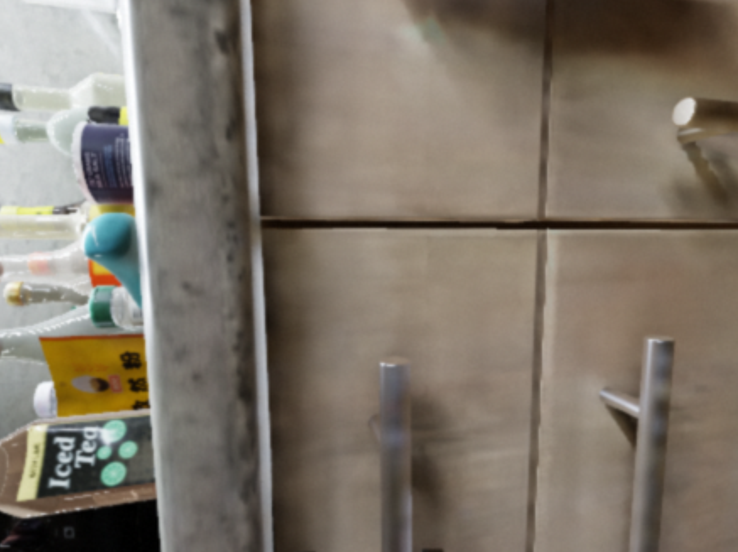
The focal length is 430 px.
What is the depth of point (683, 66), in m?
0.217
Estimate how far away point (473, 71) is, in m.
0.187
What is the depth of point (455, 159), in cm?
19.0
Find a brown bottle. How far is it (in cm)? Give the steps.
Position in the image: (92, 465)
Edge pixels: (12, 433), (22, 518)
Span in pixels = sqrt((22 - 12)^2 + (518 - 433)^2) = 86 px
Actual span ≈ 5.5 cm
Distance from the camera = focal length * actual span / span in pixels = 430 * 5.5 / 86 = 27.5 cm
